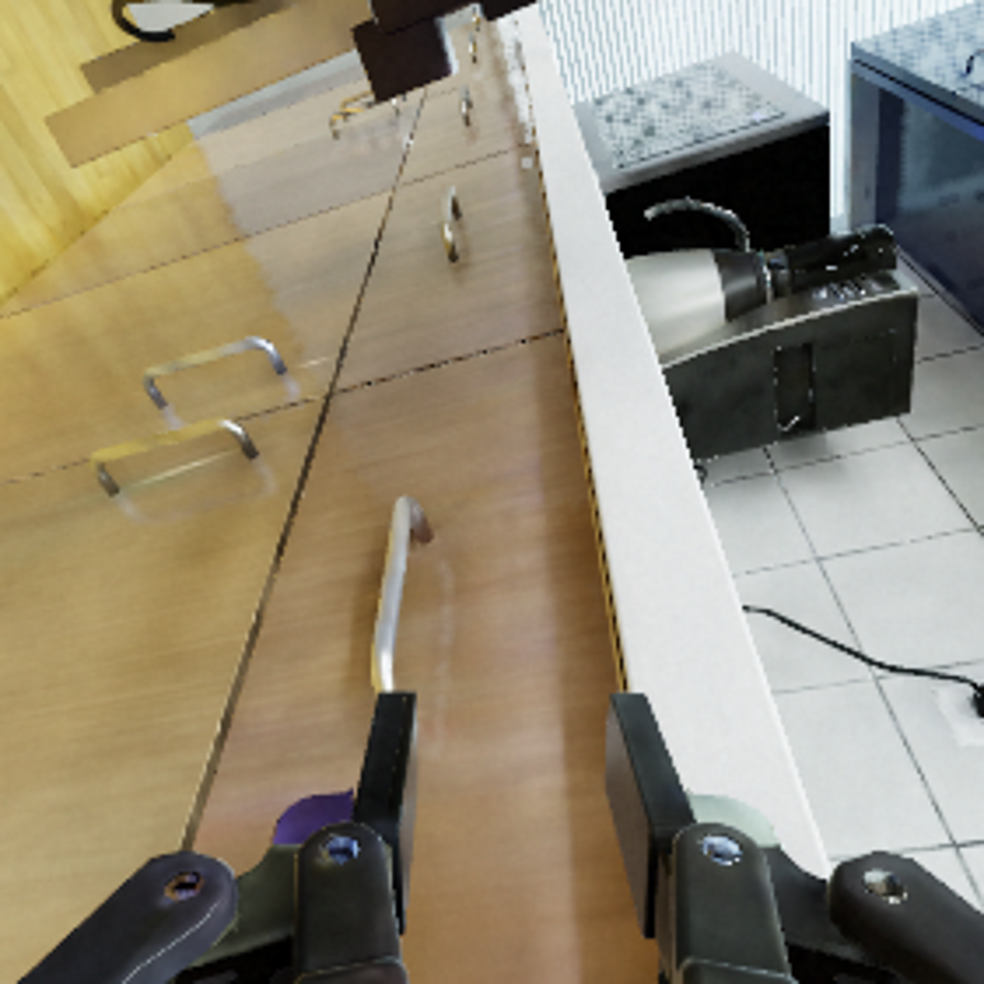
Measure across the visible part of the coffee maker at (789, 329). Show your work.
True span ≈ 25.2 cm
Edges: (770, 252), (816, 433)
Span in pixels = √((816 - 770)² + (433 - 252)²) = 187 px
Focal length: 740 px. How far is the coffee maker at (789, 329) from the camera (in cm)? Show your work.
Depth = focal length · true span / span in pixels = 740 · 25.2 / 187 = 99.7 cm
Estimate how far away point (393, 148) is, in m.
0.960
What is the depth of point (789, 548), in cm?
105.1
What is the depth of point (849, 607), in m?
0.950
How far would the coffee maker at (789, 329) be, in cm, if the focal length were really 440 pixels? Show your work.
Depth = focal length · true span / span in pixels = 440 · 25.2 / 187 = 59.3 cm
